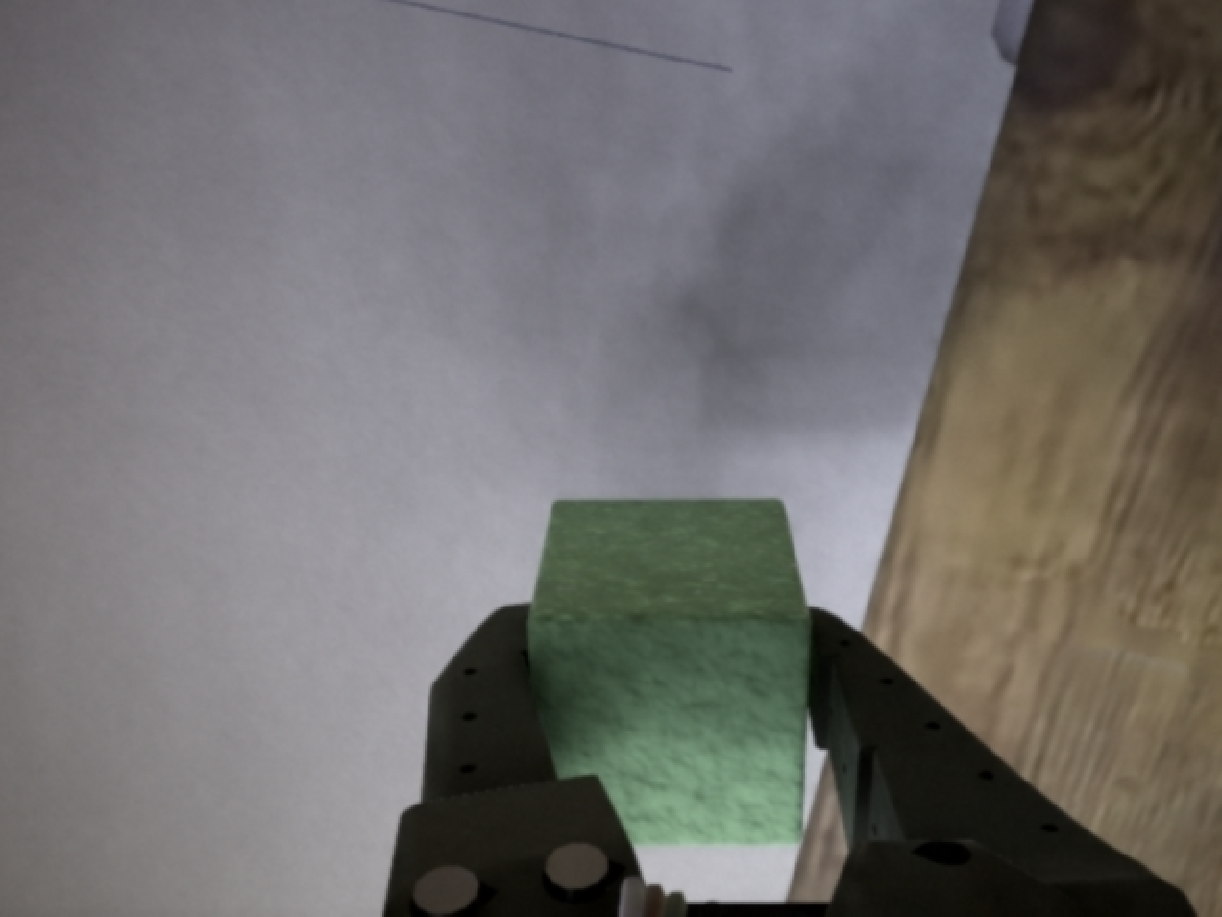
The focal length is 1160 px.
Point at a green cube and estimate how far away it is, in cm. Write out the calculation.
Pixel: (683, 693)
Endpoints: (669, 500), (669, 845)
Size in the image = 845 - 500 = 345 px
True size ≈ 4.5 cm
Distance = focal length × true size / size in the image = 1160 × 4.5 / 345 = 15.1 cm
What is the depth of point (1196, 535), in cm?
23.1
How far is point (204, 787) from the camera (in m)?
0.237
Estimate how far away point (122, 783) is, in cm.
23.7
